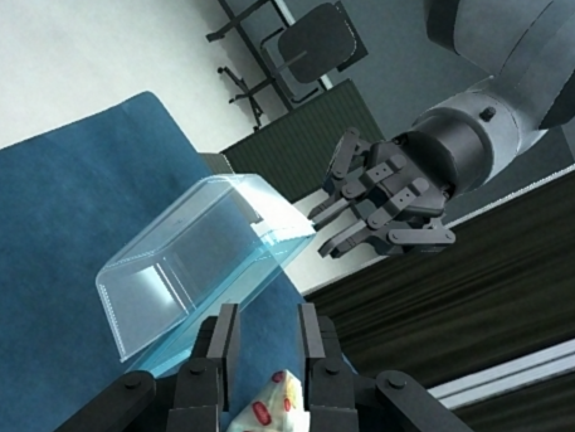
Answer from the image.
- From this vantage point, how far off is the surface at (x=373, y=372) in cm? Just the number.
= 84.5
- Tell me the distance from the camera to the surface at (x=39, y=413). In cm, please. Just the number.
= 20.0
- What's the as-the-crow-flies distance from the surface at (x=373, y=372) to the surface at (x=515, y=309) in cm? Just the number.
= 29.9
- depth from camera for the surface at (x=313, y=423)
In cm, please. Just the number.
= 10.1
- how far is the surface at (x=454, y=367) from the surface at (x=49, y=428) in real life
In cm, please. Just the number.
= 70.2
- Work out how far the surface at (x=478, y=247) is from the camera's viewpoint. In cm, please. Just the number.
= 102.8
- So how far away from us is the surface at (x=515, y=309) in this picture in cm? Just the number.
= 78.3
